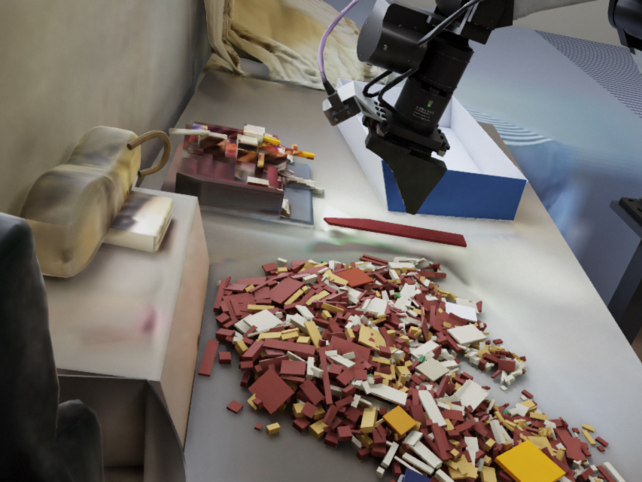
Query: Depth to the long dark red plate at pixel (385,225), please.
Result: 34.6 inches.
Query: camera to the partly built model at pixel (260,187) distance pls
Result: 32.5 inches.
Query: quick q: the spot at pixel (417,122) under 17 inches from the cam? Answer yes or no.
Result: No.
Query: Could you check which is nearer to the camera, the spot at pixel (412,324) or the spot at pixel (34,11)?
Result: The spot at pixel (34,11).
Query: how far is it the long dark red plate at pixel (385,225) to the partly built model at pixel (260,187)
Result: 7.0 inches.
